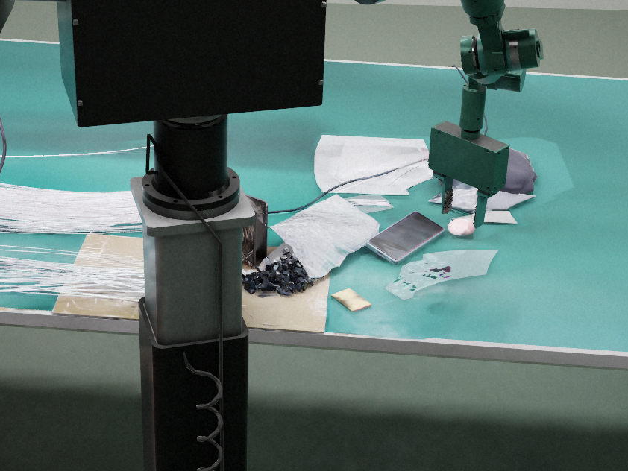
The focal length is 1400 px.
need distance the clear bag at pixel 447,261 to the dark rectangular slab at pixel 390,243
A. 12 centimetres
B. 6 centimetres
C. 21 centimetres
A.

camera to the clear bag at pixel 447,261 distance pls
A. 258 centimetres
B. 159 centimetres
A.

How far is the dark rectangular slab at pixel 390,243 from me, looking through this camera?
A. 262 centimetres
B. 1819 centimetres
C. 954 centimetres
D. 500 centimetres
A.

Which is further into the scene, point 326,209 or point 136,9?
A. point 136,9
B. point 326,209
B.

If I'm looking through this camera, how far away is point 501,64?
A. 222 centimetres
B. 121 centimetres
A.

